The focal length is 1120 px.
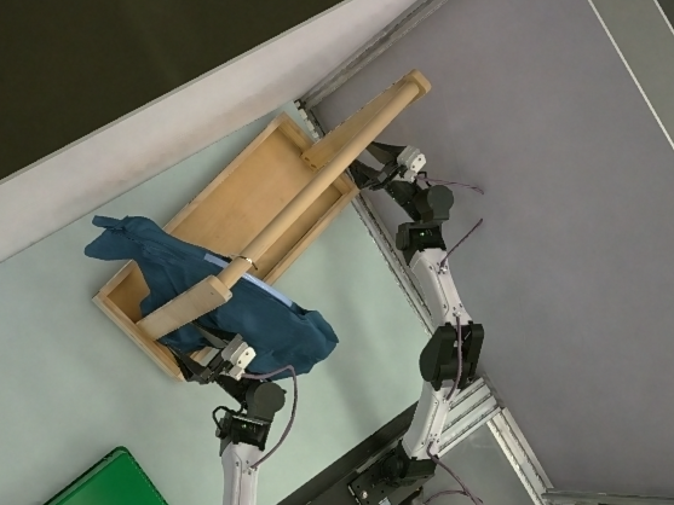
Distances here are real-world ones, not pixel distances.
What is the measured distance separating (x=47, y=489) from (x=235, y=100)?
85.1cm

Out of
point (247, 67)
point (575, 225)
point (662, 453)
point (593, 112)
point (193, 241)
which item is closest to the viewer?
point (247, 67)

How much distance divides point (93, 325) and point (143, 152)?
542mm

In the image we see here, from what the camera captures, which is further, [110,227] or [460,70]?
[460,70]

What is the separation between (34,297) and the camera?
86.26 inches

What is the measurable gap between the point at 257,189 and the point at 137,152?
0.65m

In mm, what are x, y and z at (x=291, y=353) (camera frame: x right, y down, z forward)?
(-84, 185, 2056)

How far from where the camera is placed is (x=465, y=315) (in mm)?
2115

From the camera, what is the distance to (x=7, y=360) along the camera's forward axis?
215.3cm

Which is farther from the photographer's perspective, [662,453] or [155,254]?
[662,453]

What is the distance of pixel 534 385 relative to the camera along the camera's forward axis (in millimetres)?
2380

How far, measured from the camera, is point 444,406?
2.18 meters

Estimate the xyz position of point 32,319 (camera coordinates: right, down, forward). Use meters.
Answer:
(-0.590, 0.130, 2.182)

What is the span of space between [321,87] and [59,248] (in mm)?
645

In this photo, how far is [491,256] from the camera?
7.365 ft

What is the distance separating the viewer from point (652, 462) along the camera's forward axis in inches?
84.96

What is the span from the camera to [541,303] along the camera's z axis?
2.19m
